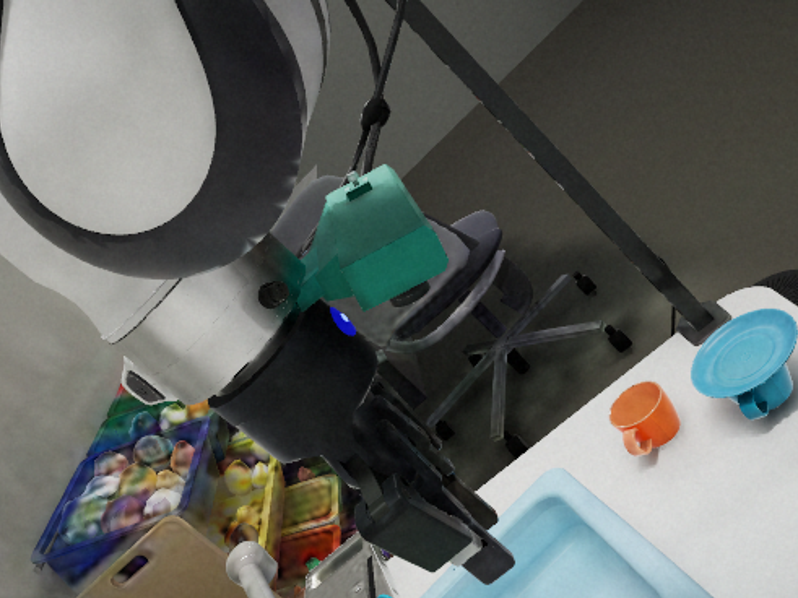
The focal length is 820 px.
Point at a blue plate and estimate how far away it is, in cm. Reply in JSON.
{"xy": [722, 376], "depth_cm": 73.3}
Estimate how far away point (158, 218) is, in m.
0.23
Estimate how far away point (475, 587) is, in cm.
74.2
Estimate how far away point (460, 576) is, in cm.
73.7
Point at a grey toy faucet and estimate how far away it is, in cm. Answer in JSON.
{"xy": [252, 563], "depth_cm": 62.1}
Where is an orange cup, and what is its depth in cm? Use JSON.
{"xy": [636, 410], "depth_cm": 83.0}
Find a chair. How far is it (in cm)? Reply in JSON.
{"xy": [397, 324], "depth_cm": 223.3}
